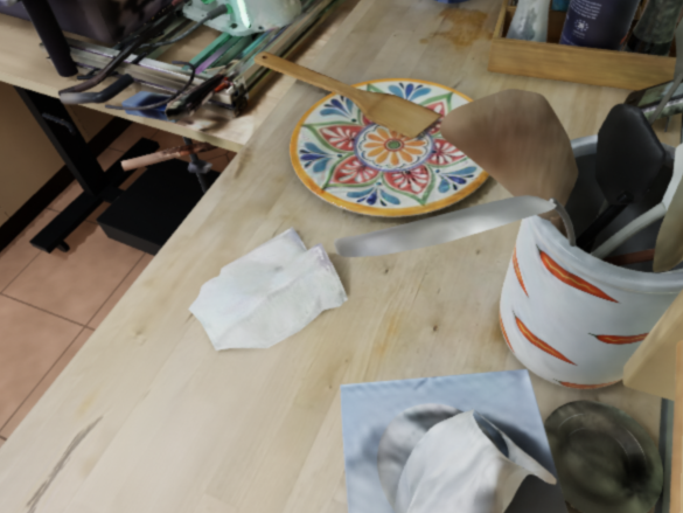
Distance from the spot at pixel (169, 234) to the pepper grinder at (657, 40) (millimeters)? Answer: 1349 mm.
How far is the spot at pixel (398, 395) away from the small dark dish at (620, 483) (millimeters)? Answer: 219 mm.
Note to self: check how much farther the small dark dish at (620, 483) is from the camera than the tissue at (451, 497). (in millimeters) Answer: 184 mm.
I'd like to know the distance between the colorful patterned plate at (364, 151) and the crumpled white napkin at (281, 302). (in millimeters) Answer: 247 mm.
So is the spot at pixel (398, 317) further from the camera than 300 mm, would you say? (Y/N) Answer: Y.
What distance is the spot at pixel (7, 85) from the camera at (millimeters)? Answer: 1697 mm.
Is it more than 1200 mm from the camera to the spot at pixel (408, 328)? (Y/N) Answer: N.
